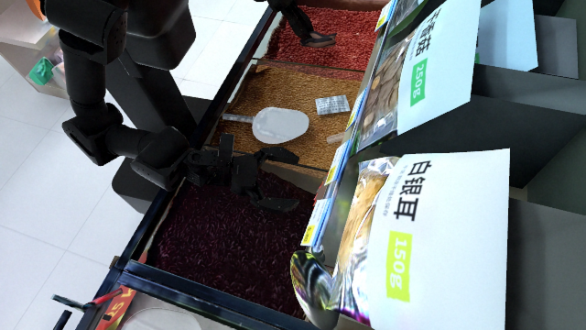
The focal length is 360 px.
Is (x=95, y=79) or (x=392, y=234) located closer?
(x=392, y=234)

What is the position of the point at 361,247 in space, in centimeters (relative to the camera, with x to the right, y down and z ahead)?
(7.2, 8.8, 37.8)

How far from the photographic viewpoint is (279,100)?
1.193 m

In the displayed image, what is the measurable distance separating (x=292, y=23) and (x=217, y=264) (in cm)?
78.0

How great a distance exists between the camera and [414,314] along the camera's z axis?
0.977ft

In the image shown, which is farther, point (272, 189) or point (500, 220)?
point (272, 189)

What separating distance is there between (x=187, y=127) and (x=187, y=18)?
0.561m

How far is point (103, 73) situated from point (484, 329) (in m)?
0.882

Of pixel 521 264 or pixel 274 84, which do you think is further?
pixel 274 84

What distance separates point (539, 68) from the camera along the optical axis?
1.422 ft

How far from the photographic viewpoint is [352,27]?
1.388 m

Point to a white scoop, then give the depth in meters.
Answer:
[282,122], 1.080 meters

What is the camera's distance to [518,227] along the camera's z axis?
0.326 m

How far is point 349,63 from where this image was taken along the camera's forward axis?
126.1 centimetres

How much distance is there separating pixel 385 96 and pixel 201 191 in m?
0.686

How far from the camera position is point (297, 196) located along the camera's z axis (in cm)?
108.0

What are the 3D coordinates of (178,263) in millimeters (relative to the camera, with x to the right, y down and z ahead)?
(-299, 256, 931)

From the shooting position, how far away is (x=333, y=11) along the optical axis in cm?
141.8
